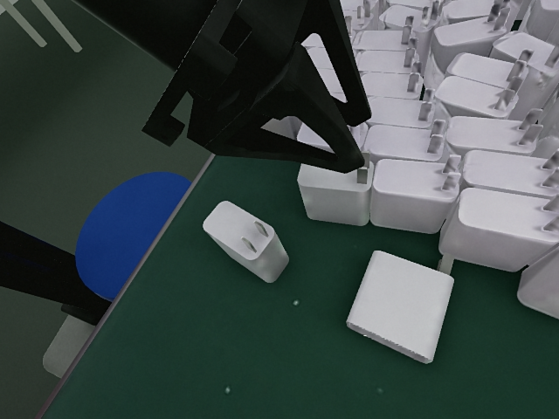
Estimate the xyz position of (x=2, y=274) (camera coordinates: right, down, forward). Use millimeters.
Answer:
(-499, 117, 554)

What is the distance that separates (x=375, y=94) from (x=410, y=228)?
0.350 feet

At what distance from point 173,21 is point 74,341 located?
99.2cm

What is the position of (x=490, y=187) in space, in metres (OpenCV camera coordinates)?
(0.127, -0.013, 0.185)

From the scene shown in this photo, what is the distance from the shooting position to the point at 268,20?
106 millimetres

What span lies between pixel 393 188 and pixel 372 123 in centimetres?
6.0

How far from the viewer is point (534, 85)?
227mm

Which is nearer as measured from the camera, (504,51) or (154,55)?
(154,55)

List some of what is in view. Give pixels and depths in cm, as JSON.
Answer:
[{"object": "white charger casing", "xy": [400, 323], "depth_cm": 18.1}]

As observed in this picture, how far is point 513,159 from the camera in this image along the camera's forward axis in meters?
0.190

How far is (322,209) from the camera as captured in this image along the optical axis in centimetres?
23.7

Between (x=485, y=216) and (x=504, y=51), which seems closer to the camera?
(x=485, y=216)

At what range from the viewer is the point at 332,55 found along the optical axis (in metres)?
0.156

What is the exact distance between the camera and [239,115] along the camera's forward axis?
4.94 inches

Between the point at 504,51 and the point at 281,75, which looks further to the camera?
the point at 504,51

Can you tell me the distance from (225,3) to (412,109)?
0.172 m

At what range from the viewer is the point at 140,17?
111 mm

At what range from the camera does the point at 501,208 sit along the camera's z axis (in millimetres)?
177
